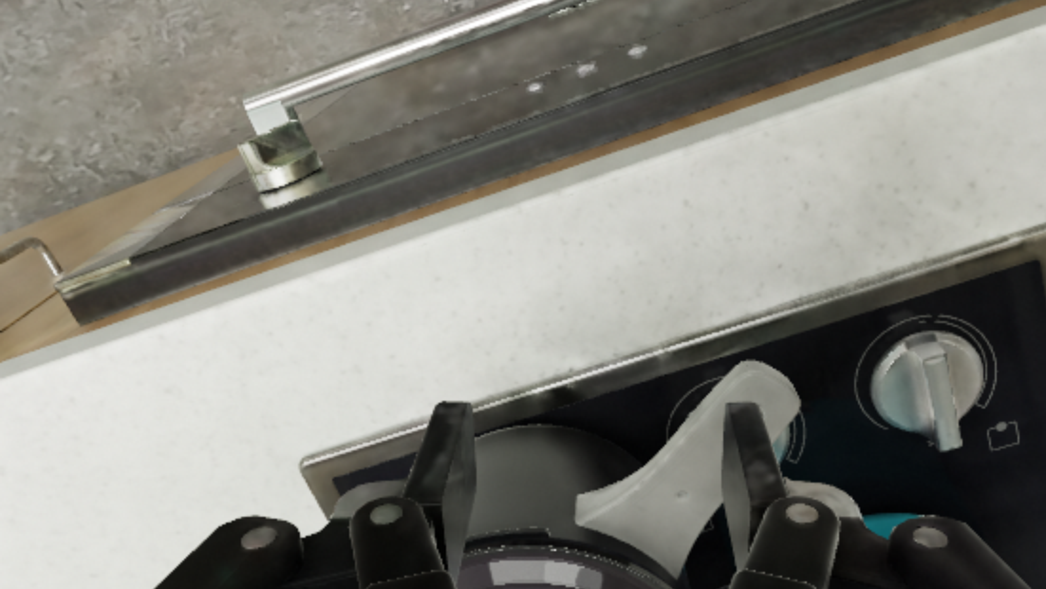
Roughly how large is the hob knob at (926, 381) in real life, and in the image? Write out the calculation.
Physical size: about 4.1 cm
Edges: (909, 431), (944, 331)
Size in pixels = sqrt((944 - 909)^2 + (431 - 331)^2) = 106 px
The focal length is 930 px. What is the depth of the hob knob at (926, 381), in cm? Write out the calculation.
Distance from the camera = focal length * physical size / size in pixels = 930 * 4.1 / 106 = 36.0 cm
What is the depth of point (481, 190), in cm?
46.0
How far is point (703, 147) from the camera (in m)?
0.32
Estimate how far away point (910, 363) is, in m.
0.34
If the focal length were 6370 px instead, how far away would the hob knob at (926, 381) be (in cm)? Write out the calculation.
Distance from the camera = focal length * physical size / size in pixels = 6370 * 4.1 / 106 = 246.4 cm
